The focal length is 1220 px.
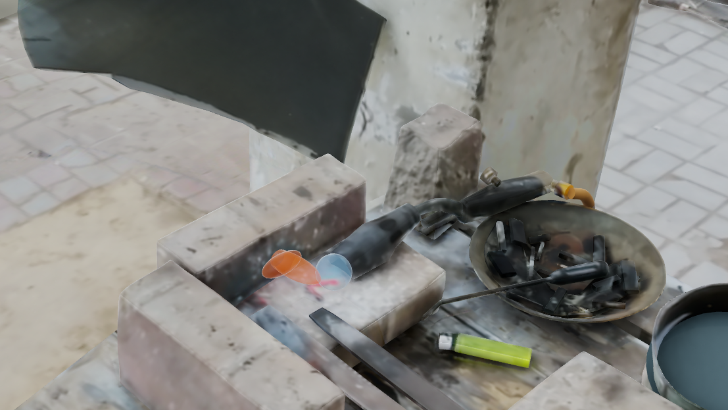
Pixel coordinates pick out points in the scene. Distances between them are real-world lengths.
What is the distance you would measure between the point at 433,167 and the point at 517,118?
8.68 inches

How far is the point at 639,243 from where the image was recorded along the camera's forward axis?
1165 mm

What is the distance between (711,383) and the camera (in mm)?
1010

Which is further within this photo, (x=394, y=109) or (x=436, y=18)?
(x=394, y=109)

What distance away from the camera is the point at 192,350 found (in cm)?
90.8

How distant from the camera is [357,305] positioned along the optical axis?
40.53 inches

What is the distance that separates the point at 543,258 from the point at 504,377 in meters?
0.164

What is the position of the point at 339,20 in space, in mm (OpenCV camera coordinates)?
(-26, -194, 1283)

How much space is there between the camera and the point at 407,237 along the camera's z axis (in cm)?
120.3

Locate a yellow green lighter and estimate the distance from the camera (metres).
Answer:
[507,355], 1.057 metres

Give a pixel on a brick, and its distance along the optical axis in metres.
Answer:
(196, 343), 0.913 metres

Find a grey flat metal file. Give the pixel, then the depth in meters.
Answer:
(399, 379), 0.949 meters

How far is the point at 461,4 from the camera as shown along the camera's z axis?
122.5 centimetres

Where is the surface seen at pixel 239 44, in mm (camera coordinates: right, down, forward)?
(-123, -158, 1203)

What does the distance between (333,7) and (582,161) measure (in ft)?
1.282

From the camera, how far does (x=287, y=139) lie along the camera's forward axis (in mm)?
1189

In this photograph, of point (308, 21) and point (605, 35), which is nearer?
point (308, 21)

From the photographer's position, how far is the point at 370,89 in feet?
4.489

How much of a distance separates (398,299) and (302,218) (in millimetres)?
108

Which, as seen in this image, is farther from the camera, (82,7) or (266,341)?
(82,7)
